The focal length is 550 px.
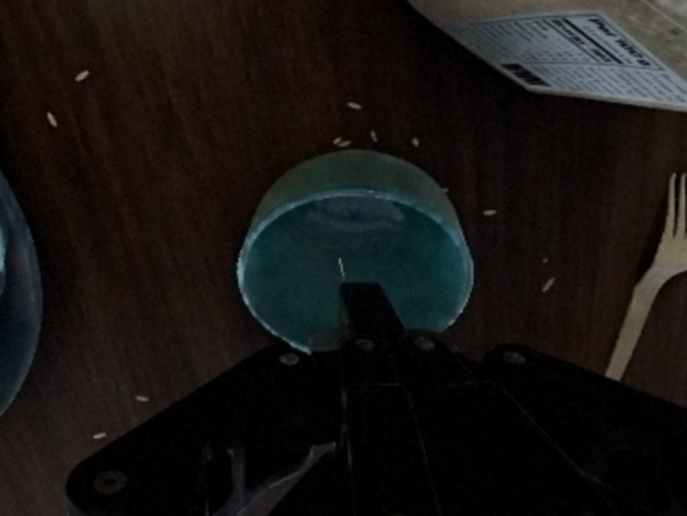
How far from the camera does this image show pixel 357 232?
271 millimetres

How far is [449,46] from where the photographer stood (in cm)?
26.0

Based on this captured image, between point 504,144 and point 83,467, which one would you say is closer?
point 83,467

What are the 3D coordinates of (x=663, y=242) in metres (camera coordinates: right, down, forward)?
(0.163, -0.007, 0.319)

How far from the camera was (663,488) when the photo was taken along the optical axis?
4.74 inches

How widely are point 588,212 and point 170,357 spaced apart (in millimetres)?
231

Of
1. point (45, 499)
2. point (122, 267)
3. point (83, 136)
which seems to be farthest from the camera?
point (45, 499)

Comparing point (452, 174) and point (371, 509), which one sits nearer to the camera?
point (371, 509)

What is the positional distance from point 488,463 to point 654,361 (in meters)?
0.32

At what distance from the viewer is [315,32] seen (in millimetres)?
240

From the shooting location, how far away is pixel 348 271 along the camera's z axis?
27.5 centimetres

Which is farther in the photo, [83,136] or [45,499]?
[45,499]

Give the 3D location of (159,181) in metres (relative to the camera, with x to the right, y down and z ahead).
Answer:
(-0.083, -0.035, 0.241)

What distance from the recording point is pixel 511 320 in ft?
1.07

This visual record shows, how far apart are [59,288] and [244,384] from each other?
0.583 feet

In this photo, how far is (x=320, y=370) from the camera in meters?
0.13

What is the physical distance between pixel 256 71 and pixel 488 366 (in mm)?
167

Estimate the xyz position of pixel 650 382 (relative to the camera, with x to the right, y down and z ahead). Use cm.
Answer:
(18.7, 7.8, 37.4)

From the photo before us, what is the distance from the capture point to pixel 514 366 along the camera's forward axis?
125mm

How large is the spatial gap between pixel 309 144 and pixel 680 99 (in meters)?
0.14

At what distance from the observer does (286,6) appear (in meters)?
0.23

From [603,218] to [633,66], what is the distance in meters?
0.15

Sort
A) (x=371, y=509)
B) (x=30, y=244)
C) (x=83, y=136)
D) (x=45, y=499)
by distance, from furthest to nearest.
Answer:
(x=45, y=499) > (x=83, y=136) > (x=30, y=244) > (x=371, y=509)
